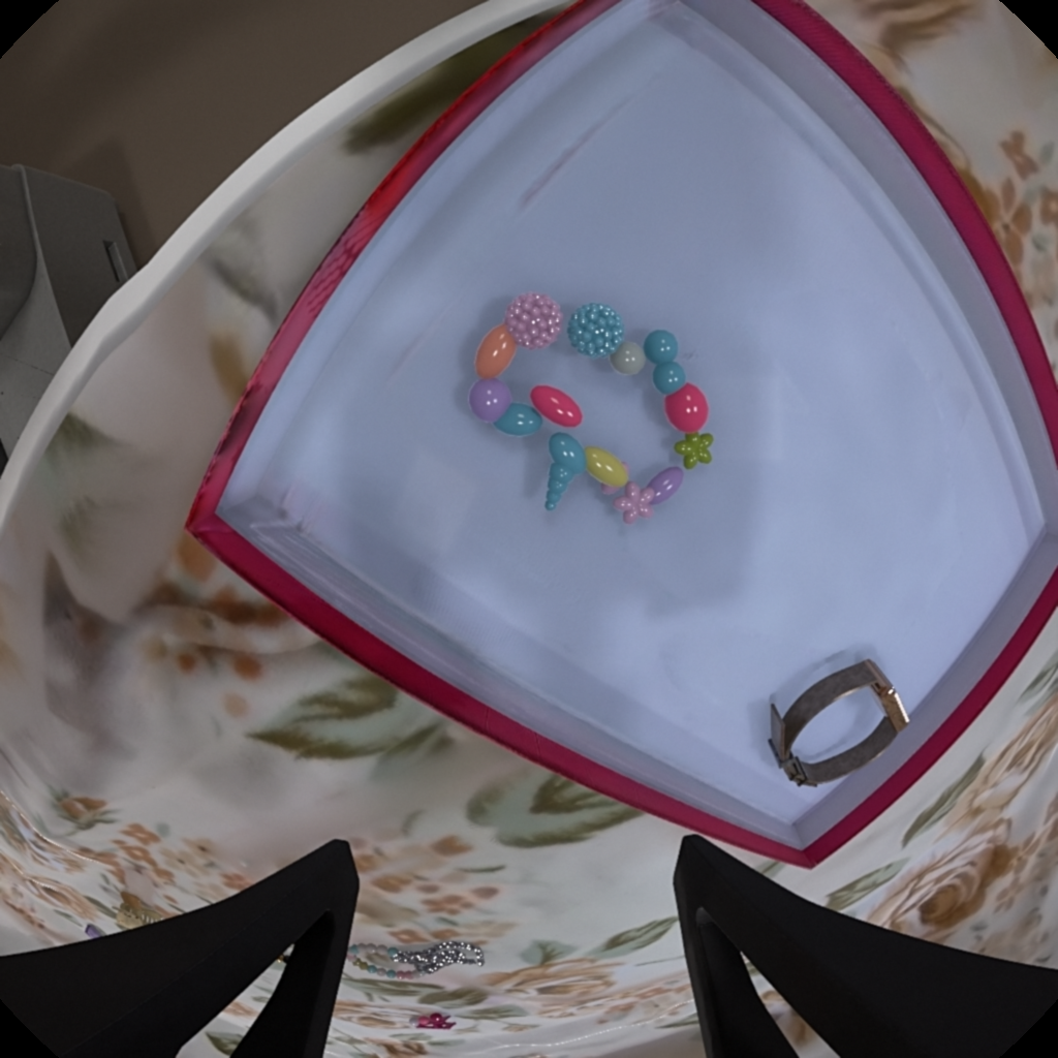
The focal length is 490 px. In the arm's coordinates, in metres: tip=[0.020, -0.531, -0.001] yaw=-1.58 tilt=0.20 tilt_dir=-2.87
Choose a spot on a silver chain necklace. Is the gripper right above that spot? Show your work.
Silver chain necklace: pixel (438, 960)
Going straight down, the gripper lands at: (505, 665)
Error right in the image ≈ -0.049 m
Error up in the image ≈ -0.226 m
Image right, in the arm's axes = (cos(yaw), sin(yaw)) = (cos(-1.58), sin(-1.58)) = (-0.009, -1.000)
Image up, in the arm's axes = (-sin(yaw), cos(yaw)) = (1.000, -0.009)
Move = error right * image right + error up * image up = -0.049 * (-0.009, -1.000) + (-0.226) * (1.000, -0.009) = (-0.226, 0.051) m
New position = tip + move = (0.020, -0.531) + (-0.226, 0.051) = (-0.206, -0.480) m
Distance to move = sqrt((-0.226)^2 + 0.051^2) = 0.232 m
Lined up (within 0.02 m)? 0.232 >= 0.02, so no
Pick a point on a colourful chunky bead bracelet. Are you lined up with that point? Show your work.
Colourful chunky bead bracelet: pixel (525, 313)
Going straight down, the gripper lands at: (505, 665)
Error right in the image ≈ 0.005 m
Error up in the image ≈ 0.099 m
Image right, in the arm's axes = (cos(yaw), sin(yaw)) = (cos(-1.58), sin(-1.58)) = (-0.009, -1.000)
Image up, in the arm's axes = (-sin(yaw), cos(yaw)) = (1.000, -0.009)
Move = error right * image right + error up * image up = 0.005 * (-0.009, -1.000) + 0.099 * (1.000, -0.009) = (0.099, -0.006) m
New position = tip + move = (0.020, -0.531) + (0.099, -0.006) = (0.119, -0.537) m
Distance to move = sqrt(0.099^2 + (-0.006)^2) = 0.099 m
Lined up (within 0.02 m)? 0.099 >= 0.02, so no
